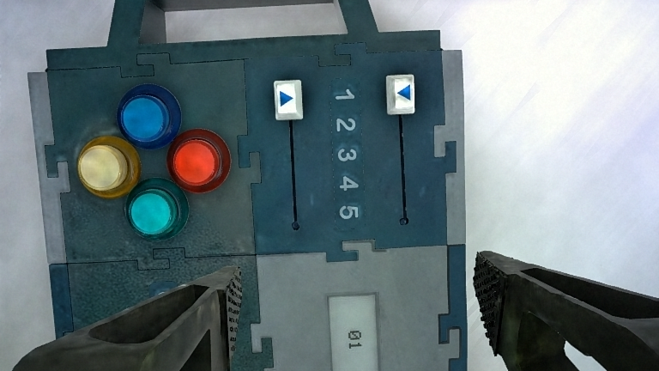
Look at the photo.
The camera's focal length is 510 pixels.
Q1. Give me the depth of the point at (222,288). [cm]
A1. 12.3

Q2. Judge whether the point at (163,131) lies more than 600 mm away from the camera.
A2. no

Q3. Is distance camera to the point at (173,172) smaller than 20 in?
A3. yes

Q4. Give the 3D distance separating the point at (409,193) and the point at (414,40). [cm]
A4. 7.8

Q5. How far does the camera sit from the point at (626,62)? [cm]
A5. 34.5

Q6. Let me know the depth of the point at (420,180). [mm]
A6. 264

